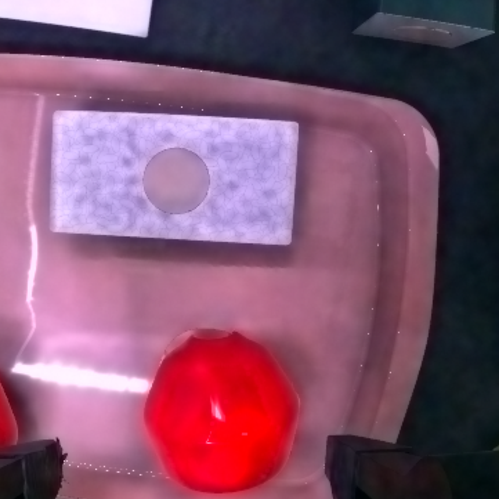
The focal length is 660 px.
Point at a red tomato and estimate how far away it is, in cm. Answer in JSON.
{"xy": [223, 419], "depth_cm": 19.5}
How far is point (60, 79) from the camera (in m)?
0.203
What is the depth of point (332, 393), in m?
0.219
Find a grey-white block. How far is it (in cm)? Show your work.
Location: (184, 154)
Opposite edges: (51, 169), (295, 183)
Size in pixels = √((295 - 51)² + (183 - 169)²) = 244 px
Real size ≈ 7.1 cm
Depth = focal length × real size / size in pixels = 660 × 7.1 / 244 = 19.2 cm
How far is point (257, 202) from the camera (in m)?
0.189
